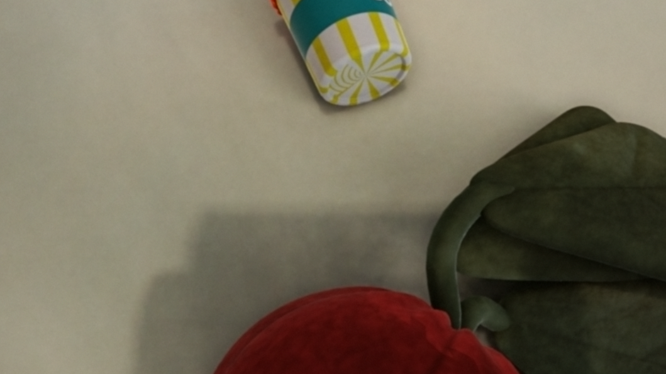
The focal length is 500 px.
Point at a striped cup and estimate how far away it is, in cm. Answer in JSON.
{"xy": [345, 41], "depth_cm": 16.0}
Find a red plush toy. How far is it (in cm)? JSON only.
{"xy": [659, 297], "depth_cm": 14.1}
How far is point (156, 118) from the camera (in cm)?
18.8
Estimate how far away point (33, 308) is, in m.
0.158
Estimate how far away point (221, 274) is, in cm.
16.2
